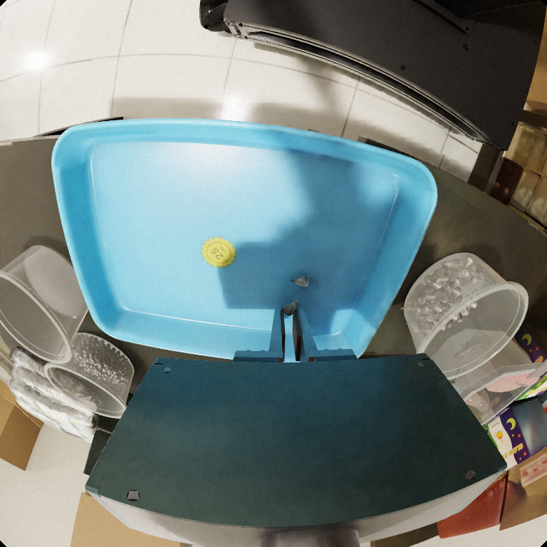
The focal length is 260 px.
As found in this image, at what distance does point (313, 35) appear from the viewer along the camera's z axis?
0.846ft

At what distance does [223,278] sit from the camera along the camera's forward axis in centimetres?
20.8

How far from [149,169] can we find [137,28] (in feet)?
2.12

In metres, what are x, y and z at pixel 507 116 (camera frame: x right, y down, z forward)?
(0.434, -0.291, 0.286)

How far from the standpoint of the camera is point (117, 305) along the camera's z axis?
0.738ft

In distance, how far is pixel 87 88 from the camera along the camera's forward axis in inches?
18.37

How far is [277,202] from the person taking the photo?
0.560ft

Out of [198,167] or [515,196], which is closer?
[198,167]

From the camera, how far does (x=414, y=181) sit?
5.67 inches

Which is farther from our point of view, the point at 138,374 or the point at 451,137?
the point at 451,137

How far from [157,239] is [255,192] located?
0.08m

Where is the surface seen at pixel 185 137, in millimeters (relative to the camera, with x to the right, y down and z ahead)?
(-54, -84, 141)

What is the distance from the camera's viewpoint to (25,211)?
0.17 meters

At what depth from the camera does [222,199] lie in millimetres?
169

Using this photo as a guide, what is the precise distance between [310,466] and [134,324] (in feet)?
0.70

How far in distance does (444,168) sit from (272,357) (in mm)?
766

